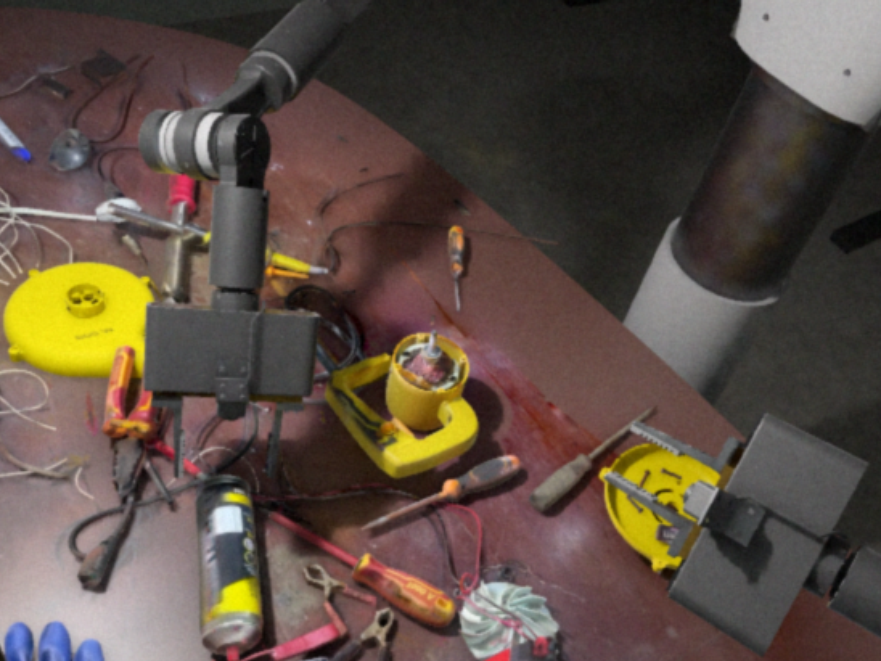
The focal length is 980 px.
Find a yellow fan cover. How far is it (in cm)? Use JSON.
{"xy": [79, 349], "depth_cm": 102.5}
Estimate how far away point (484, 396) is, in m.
1.155
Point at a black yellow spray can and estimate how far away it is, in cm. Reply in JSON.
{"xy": [224, 616], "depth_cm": 84.5}
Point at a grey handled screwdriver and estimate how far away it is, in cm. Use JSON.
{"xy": [544, 500], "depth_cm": 105.0}
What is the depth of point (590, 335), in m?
1.266
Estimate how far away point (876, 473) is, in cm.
226.3
